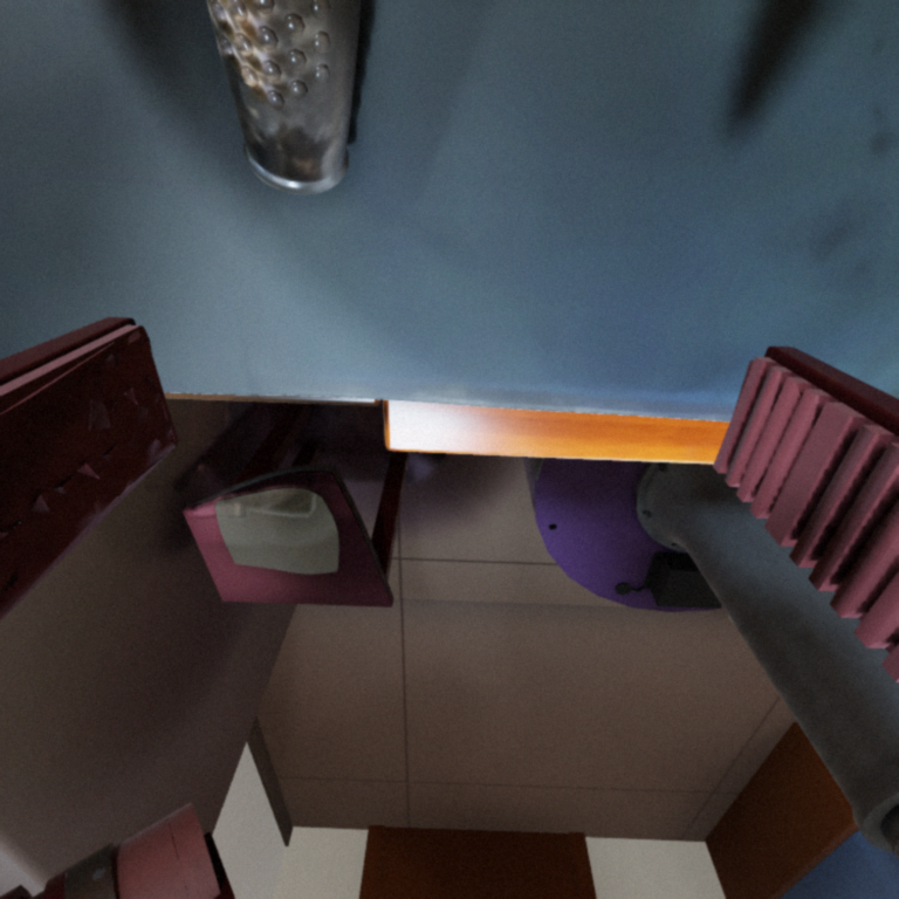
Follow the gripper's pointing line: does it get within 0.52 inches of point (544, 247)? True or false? false
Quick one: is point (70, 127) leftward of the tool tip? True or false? true
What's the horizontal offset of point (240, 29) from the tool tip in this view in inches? left by 1.4
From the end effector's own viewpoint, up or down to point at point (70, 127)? up
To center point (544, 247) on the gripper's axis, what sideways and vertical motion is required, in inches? right by 1.0 and up by 0.5
